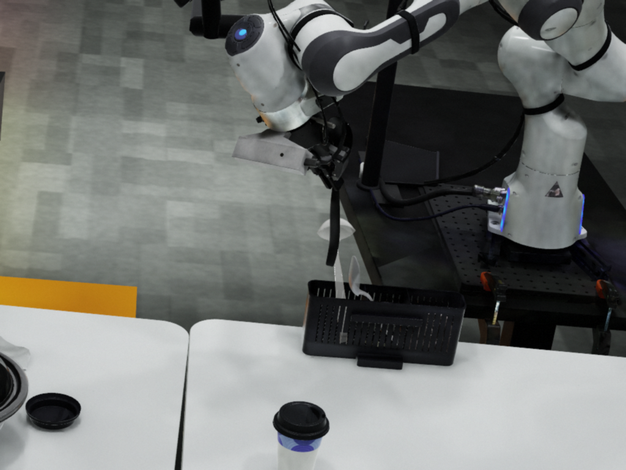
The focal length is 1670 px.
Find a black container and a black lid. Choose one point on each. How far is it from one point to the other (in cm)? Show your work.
Black container: pixel (323, 308), depth ≈ 271.7 cm
Black lid: pixel (65, 407), depth ≈ 252.0 cm
Difference across the image ≈ 41.5 cm
Depth difference = 271.7 - 252.0 = 19.7 cm
Straight-line distance = sqrt(difference across the image^2 + depth difference^2) = sqrt(41.5^2 + 19.7^2) = 45.9 cm
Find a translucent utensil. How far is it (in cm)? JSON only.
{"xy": [351, 278], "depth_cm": 268.0}
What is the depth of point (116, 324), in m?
2.777
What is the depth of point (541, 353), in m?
2.867
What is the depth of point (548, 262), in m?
3.051
